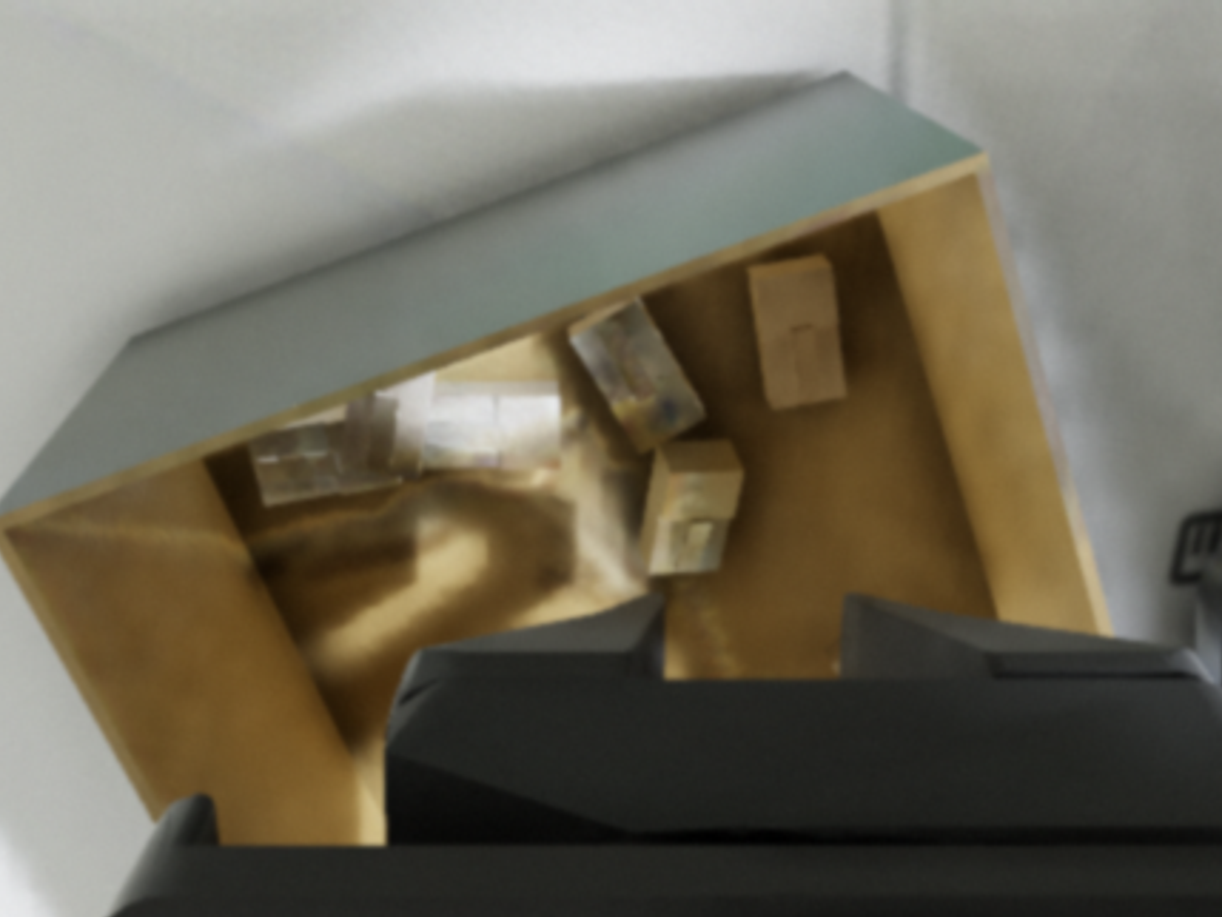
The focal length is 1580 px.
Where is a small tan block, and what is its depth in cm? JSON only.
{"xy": [699, 485], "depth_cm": 23.8}
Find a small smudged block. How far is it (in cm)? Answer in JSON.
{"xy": [636, 383], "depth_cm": 23.6}
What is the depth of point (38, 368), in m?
0.24
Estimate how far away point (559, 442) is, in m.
0.24
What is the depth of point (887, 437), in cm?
25.3
